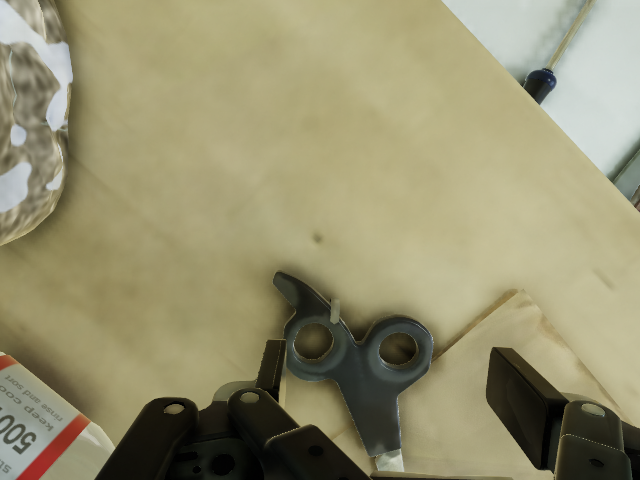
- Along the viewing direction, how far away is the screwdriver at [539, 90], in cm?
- 32.9cm
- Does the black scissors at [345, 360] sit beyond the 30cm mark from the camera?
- no
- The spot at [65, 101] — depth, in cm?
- 14.3cm
